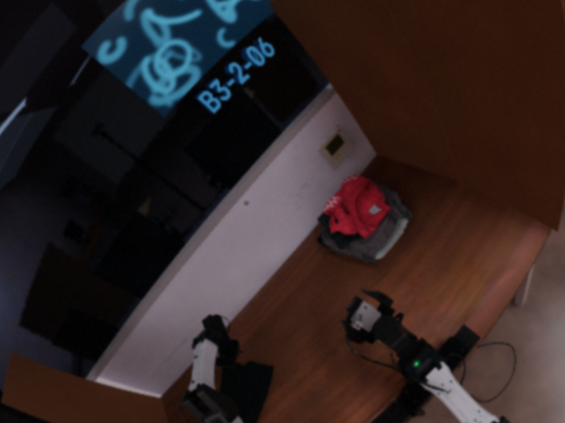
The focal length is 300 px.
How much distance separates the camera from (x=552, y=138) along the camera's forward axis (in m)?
0.446

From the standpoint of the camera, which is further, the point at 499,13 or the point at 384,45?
the point at 384,45

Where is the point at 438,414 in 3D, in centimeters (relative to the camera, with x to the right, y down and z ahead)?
(76.4, 95.5, 106.6)

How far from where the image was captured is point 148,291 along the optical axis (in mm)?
1056

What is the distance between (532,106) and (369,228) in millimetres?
657

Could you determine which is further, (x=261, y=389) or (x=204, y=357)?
(x=261, y=389)

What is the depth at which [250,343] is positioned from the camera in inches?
43.88

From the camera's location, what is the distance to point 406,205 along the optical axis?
3.405 feet

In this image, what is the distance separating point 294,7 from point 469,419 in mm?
1105

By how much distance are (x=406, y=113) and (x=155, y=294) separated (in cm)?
108.4

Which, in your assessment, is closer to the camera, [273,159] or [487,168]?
[487,168]

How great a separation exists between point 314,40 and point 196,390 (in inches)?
42.11

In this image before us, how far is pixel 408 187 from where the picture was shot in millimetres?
1080

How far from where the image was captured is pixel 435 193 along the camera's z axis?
0.983 meters

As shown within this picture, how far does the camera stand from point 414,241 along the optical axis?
93.7cm

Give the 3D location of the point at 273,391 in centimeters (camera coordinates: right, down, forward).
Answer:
(-2.9, 63.2, 91.9)

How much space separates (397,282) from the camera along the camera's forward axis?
89.4 cm
